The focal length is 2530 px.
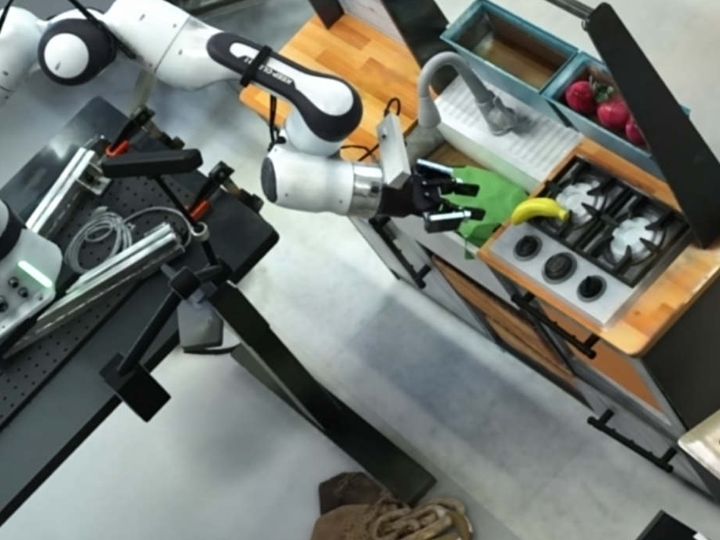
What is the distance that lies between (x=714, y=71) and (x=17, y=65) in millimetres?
1558

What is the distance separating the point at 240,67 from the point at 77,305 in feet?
1.916

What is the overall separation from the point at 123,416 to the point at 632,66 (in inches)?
71.67

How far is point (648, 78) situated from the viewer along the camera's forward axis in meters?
3.660

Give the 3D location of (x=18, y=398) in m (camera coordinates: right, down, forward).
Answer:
(-0.565, 0.213, 4.174)

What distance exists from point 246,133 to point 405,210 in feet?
5.064

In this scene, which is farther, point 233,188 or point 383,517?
point 383,517

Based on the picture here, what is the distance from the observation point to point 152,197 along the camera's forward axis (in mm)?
4311

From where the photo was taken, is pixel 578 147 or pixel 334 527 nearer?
pixel 578 147

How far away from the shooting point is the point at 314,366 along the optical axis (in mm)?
4950

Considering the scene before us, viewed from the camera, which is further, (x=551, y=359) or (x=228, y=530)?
(x=228, y=530)

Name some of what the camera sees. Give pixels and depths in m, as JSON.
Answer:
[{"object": "toy radish", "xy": [585, 99], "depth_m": 3.976}, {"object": "yellow banana", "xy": [550, 207], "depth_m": 4.011}, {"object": "grey faucet", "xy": [433, 119], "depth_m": 4.138}]

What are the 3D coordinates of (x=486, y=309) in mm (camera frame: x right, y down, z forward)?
(225, 70, 4483)

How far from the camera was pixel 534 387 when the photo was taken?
4.655 m

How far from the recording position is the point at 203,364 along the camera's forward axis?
16.727ft

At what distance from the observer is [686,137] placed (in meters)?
3.760

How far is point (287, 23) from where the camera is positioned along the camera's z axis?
220.79 inches

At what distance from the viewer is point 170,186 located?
4307 millimetres
